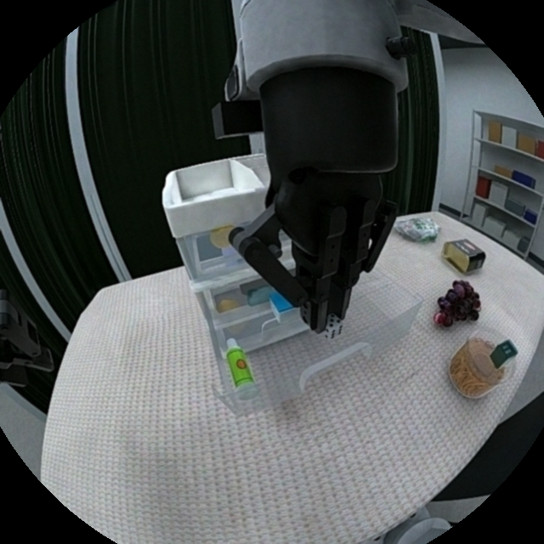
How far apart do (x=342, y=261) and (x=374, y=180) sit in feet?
0.221

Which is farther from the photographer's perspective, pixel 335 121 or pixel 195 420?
pixel 195 420

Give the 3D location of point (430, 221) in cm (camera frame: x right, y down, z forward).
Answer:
(48.1, -15.4, 51.9)

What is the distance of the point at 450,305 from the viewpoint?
274 millimetres

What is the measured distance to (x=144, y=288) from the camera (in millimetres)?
450

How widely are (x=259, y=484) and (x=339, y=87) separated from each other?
302 millimetres

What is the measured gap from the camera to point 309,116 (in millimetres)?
70

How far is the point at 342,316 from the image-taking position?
171 mm

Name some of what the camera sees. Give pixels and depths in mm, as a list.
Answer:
- black meat can [472, 255]: 346 mm
- small green box [501, 354]: 128 mm
- white die [333, 325]: 164 mm

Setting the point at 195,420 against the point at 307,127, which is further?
the point at 195,420

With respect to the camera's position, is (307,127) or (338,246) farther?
(338,246)

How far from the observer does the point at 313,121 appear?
0.071 m

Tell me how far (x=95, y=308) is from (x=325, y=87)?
0.585 metres

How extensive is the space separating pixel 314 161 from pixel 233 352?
0.173 m

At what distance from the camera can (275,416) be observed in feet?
0.695

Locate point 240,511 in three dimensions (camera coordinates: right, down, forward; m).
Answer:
(-0.031, 0.237, 0.116)

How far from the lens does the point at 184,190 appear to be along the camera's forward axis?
0.293 metres

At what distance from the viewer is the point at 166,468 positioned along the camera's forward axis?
0.150 metres
